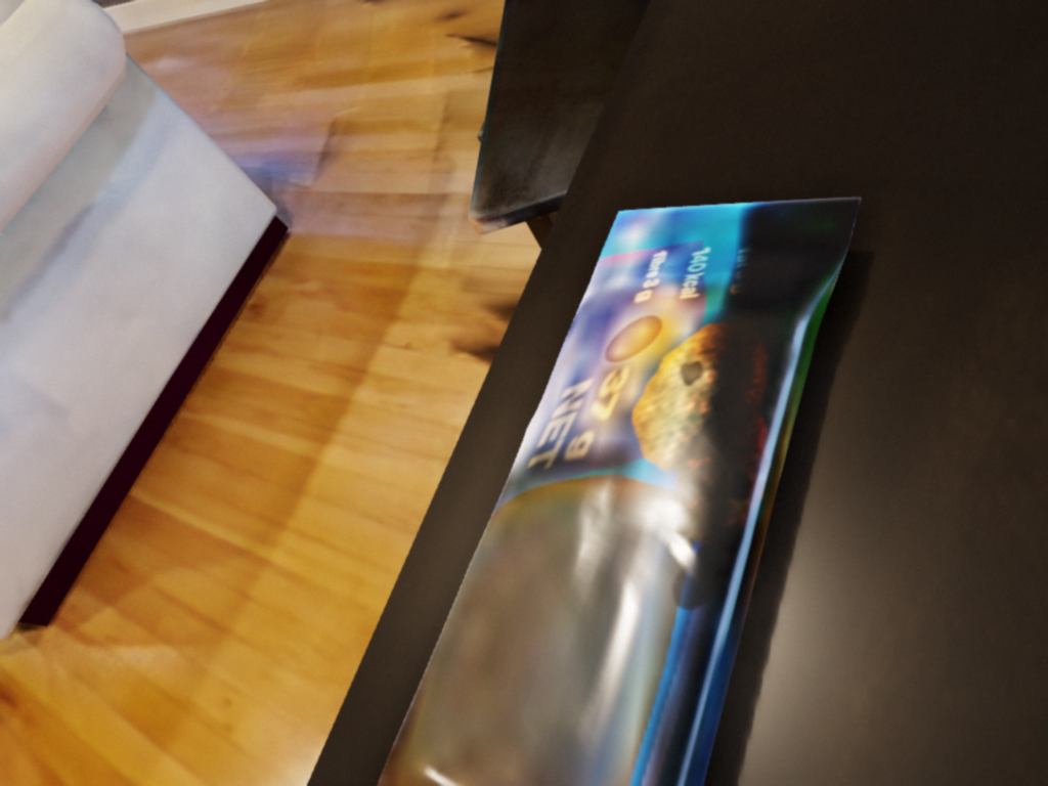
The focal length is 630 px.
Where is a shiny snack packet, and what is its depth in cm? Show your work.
Position in the image: (659, 423)
Opposite edges: (513, 463), (766, 531)
Size in pixels = √((766 − 513)² + (531 − 463)²) = 262 px
Real size ≈ 4.1 cm
Depth = focal length × real size ÷ size in pixels = 630 × 4.1 ÷ 262 = 9.9 cm
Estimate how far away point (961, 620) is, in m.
0.088
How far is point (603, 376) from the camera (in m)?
0.106
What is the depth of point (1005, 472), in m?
0.094
